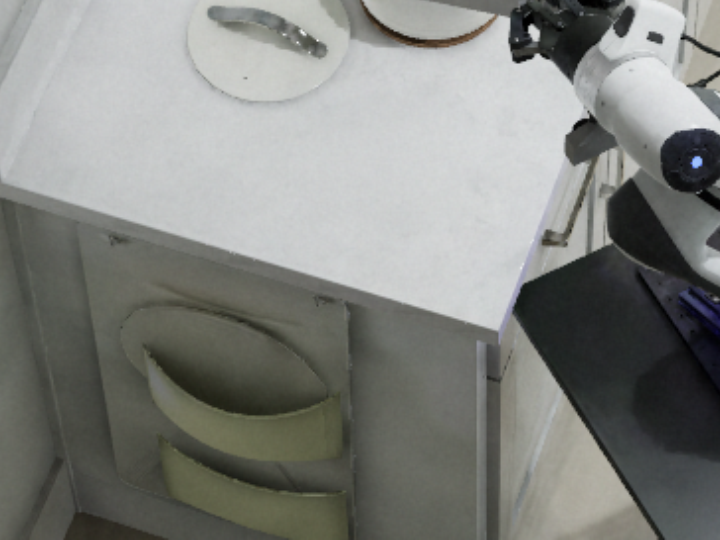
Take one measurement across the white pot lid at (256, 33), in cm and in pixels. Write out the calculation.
Actual span ≈ 20.2 cm
Edge pixels: (190, 19), (345, 52)
Apparent span = √((345 - 190)² + (52 - 19)²) = 158 px
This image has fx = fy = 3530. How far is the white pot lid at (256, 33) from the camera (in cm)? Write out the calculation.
Depth = focal length · actual span / apparent span = 3530 · 20.2 / 158 = 451.3 cm
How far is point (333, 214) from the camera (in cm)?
425.6
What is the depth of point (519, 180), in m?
4.265
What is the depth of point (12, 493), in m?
4.814
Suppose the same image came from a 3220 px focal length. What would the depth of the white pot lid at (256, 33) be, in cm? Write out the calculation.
Depth = focal length · actual span / apparent span = 3220 · 20.2 / 158 = 411.7 cm
